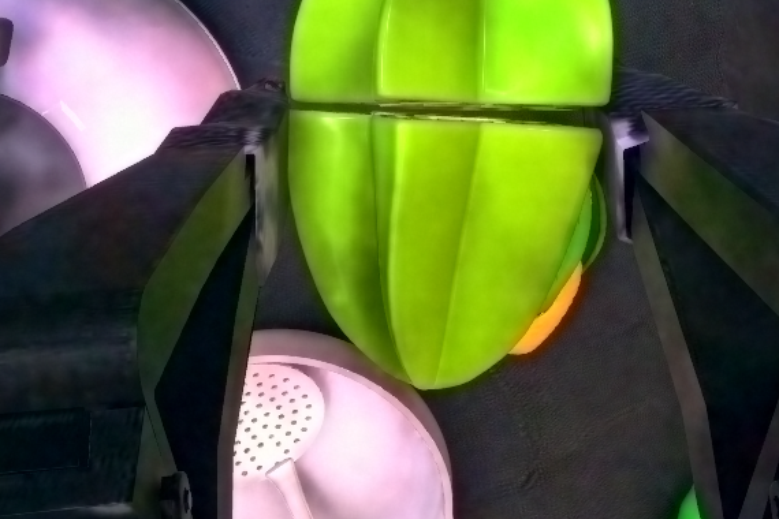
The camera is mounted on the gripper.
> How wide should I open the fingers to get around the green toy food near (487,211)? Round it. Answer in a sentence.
The green toy food near (487,211) has a width of 0.04 metres.
